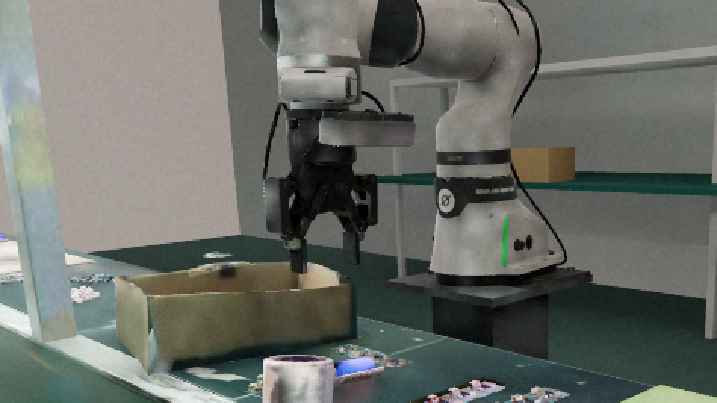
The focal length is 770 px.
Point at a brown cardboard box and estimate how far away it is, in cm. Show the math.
Location: (291, 308)
Endpoints: (116, 327), (356, 302)
Apparent span = sqrt((356 - 116)^2 + (327 - 302)^2) = 241 px
Actual span ≈ 29.5 cm
Depth = focal length * actual span / apparent span = 770 * 29.5 / 241 = 94.3 cm
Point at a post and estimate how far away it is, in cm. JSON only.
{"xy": [8, 76], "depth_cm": 89.9}
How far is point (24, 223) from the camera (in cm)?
93.4
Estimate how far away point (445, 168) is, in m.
1.121
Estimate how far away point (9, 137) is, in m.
0.910
